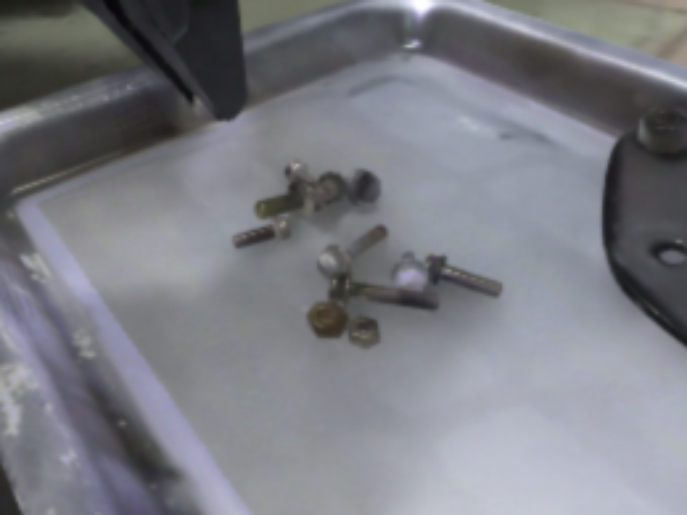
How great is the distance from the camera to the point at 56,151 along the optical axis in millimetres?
226

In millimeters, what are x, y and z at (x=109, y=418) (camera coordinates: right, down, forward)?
(-50, 34, 153)

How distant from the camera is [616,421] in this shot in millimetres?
157

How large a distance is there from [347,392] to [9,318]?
76 mm

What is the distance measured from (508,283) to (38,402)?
112 millimetres

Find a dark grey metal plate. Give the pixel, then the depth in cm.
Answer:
(683, 167), 20.4 cm

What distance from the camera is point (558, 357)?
0.556 feet

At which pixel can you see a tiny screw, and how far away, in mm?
(342, 286), 175 mm

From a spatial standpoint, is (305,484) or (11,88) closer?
(305,484)

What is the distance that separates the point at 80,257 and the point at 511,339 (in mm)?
111

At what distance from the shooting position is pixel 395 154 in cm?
23.2

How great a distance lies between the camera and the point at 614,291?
0.18m

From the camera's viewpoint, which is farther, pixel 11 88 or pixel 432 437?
pixel 11 88

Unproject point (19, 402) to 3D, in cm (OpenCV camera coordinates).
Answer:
(-6.1, 2.8, 13.3)

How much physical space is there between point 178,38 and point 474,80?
6.44 inches

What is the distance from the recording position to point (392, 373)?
0.17 meters

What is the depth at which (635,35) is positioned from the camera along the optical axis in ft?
0.98

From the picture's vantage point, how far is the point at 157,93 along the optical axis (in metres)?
0.24
